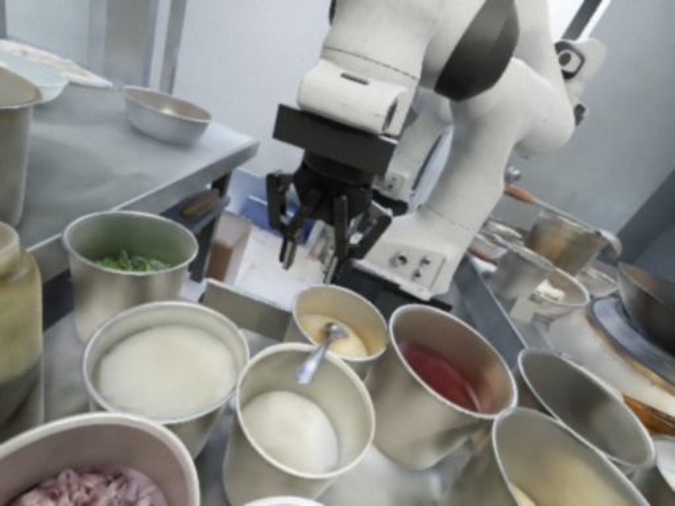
The distance from the camera to the steel bowl near (x=148, y=120) is six hundred twenty-four millimetres.
Of the spot at pixel (x=165, y=182) and the spot at pixel (x=342, y=70), the one with the larger depth is the spot at pixel (x=165, y=182).
The spot at pixel (x=353, y=161) has a depth from the camera of two hundred forty millimetres.
The spot at pixel (x=36, y=283) sits two hundred fifteen millimetres from the camera.
The camera sees the spot at pixel (x=557, y=365) at a depth of four hundred seventy-two millimetres.
Between the spot at pixel (x=414, y=463) and the steel bowl near (x=148, y=120), the distance is seven hundred nineteen millimetres.
The depth of the spot at pixel (x=414, y=463) is three hundred eighty millimetres.
From the viewpoint of this photo, the spot at pixel (x=160, y=476) is two hundred twenty-four millimetres away.
